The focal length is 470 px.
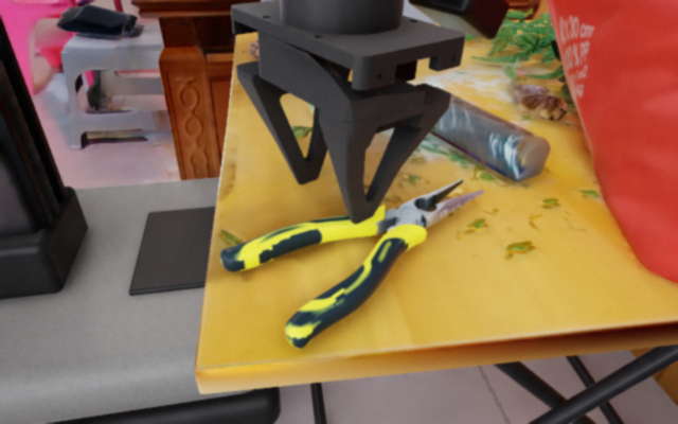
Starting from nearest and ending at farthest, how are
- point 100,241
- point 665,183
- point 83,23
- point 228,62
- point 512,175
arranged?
point 665,183 < point 512,175 < point 100,241 < point 228,62 < point 83,23

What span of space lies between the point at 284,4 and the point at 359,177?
0.277 ft

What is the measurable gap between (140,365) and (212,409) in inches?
4.50

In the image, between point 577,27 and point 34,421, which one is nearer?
point 577,27

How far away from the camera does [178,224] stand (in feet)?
2.554

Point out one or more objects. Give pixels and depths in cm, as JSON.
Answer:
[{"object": "black pouch", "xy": [91, 13], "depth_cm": 129.8}, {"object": "brown pine cone", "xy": [536, 107], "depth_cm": 41.4}]

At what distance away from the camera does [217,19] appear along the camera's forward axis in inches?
42.94

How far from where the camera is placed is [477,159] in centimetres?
35.0

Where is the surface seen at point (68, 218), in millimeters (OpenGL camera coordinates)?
(-402, -10, -694)

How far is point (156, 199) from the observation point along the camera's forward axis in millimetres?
850

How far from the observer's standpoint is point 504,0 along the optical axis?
26.0cm

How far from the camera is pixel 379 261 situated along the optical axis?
0.766 feet

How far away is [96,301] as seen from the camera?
64.1cm

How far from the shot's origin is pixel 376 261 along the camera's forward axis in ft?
0.765

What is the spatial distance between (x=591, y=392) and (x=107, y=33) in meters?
1.392

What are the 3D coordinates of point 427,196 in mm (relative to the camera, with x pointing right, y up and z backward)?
(54, 9, -287)

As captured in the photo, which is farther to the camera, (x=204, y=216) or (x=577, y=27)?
(x=204, y=216)

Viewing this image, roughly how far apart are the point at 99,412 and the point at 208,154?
566 mm
